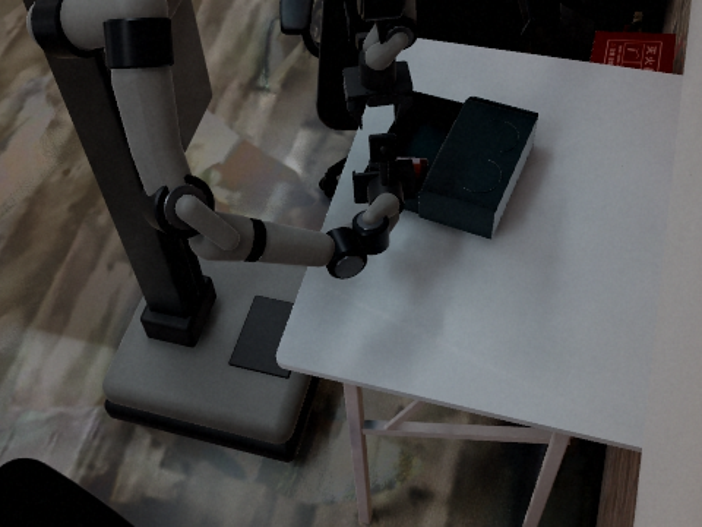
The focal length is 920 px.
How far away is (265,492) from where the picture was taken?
2169 mm

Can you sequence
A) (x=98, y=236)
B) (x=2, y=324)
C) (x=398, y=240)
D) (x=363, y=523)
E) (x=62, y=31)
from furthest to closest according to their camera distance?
(x=98, y=236)
(x=2, y=324)
(x=363, y=523)
(x=398, y=240)
(x=62, y=31)

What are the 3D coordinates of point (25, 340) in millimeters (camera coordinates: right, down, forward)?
(-875, 207, 2439)

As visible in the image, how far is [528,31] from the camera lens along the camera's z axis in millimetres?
2297

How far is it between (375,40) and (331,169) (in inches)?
48.98

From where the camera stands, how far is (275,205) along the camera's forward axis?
8.749 feet

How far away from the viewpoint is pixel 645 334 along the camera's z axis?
1506mm

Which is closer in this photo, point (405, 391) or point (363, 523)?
point (405, 391)

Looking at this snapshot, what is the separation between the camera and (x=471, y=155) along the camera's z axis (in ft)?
5.389

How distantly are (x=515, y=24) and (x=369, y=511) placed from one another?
1.267 m

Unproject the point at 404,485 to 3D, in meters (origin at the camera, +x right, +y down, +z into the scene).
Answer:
(0.125, 0.520, 2.167)

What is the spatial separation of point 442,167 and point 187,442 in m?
1.035

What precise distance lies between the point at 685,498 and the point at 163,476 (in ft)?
6.088

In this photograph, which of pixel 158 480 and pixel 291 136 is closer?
pixel 158 480

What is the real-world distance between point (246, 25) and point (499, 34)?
1084 mm

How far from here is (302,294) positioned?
1.577 meters

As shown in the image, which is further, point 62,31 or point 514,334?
point 514,334

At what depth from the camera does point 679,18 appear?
242.1cm

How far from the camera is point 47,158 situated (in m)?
2.814

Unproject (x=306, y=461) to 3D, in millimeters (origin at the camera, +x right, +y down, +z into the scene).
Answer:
(-107, 476, 2209)

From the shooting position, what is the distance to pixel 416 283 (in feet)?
5.188

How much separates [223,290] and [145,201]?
3.361 feet

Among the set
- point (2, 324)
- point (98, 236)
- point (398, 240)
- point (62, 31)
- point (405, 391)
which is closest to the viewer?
point (62, 31)
